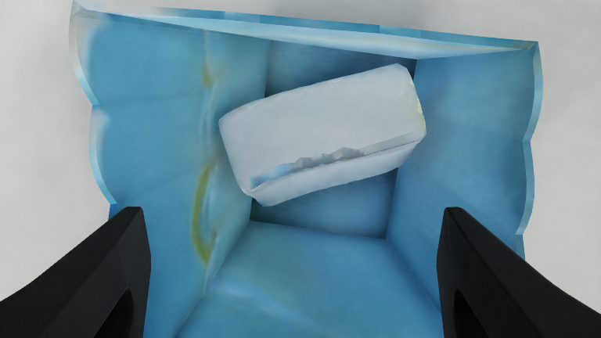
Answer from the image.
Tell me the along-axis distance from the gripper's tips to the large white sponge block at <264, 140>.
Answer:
3.7 cm
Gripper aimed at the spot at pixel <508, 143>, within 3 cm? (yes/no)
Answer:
no
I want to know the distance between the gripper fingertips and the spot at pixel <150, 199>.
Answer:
3.8 cm
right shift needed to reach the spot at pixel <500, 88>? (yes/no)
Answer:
yes
